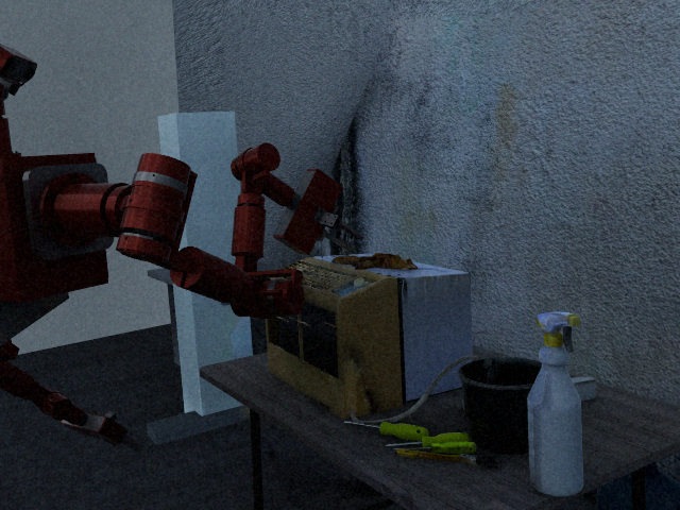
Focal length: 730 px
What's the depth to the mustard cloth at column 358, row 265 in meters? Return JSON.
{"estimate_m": 1.57}
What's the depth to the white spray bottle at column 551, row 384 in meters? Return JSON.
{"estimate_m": 1.07}
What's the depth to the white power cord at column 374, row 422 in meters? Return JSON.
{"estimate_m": 1.38}
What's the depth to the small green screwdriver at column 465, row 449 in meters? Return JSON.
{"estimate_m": 1.24}
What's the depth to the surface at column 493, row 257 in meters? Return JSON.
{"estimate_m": 2.53}
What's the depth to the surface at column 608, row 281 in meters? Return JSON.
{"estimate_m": 2.14}
